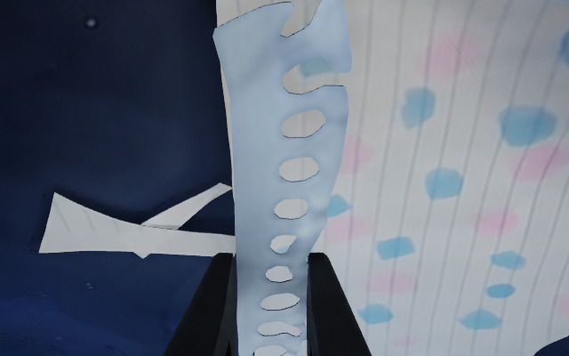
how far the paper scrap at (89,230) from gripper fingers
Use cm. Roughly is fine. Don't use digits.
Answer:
ten centimetres
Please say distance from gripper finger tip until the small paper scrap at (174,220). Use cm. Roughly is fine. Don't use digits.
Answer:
eight centimetres
